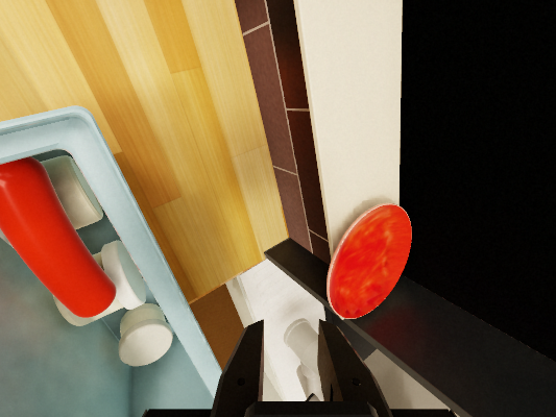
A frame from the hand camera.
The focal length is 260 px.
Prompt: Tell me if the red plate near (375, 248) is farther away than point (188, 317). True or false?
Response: true

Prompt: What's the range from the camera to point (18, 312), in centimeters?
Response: 15.3 centimeters

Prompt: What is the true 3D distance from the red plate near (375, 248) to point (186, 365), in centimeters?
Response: 21.6 centimeters

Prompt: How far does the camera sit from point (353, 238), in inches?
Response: 7.7 inches

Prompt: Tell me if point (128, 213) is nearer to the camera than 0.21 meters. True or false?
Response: true

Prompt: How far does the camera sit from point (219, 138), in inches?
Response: 10.1 inches

